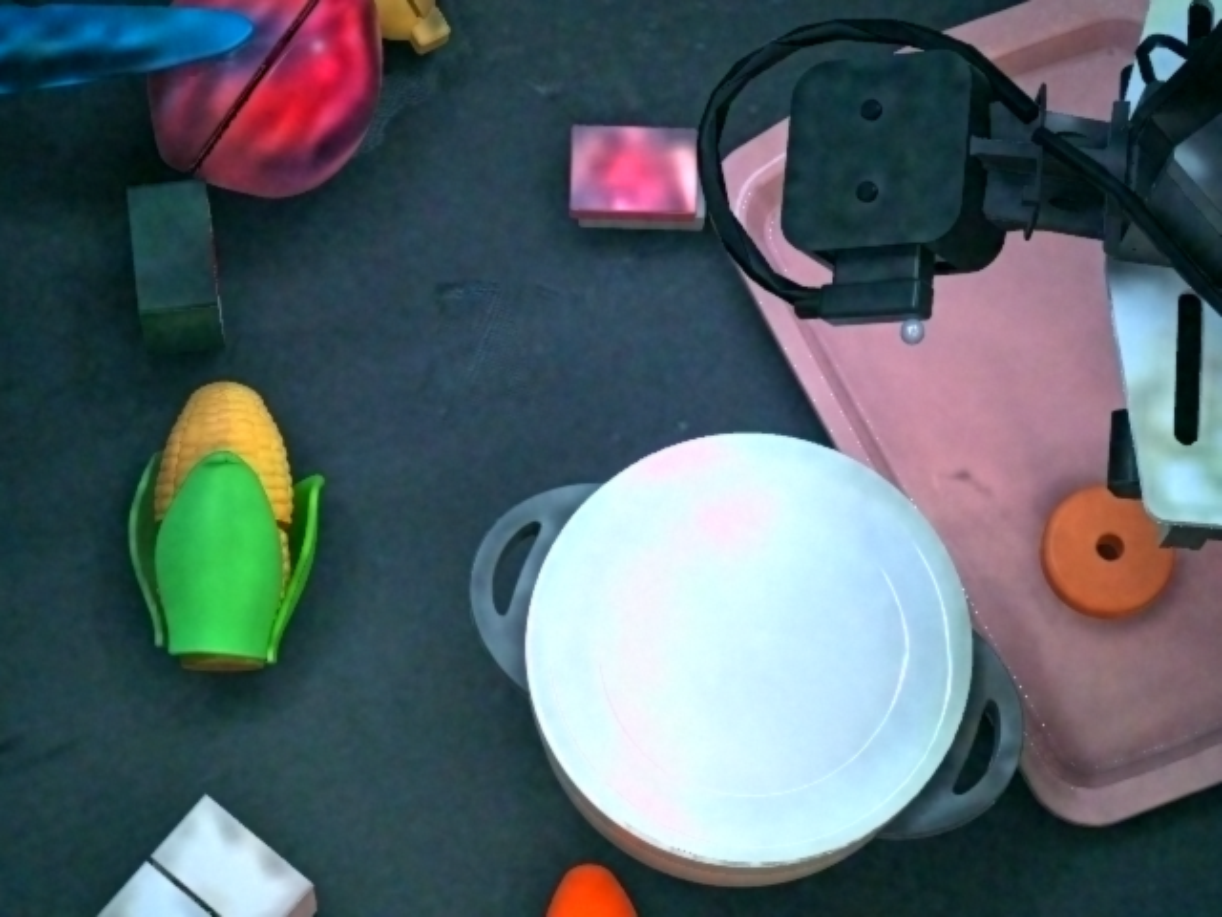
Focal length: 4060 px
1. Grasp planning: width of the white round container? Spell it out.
One hundred sixteen millimetres
